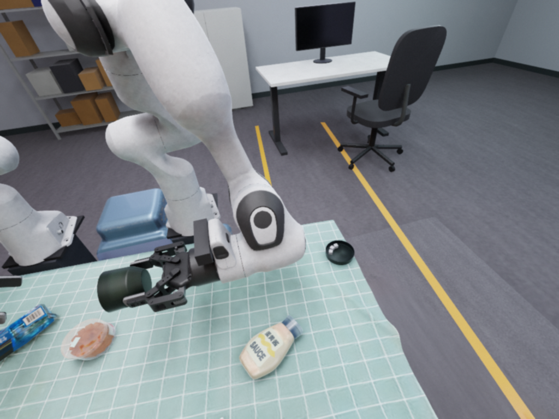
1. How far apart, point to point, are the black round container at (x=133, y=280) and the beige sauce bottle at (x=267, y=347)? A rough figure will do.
approximately 30 cm
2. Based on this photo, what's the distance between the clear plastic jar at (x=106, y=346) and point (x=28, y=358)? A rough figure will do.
approximately 19 cm
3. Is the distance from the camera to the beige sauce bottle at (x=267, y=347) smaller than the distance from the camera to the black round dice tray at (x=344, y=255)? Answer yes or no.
yes
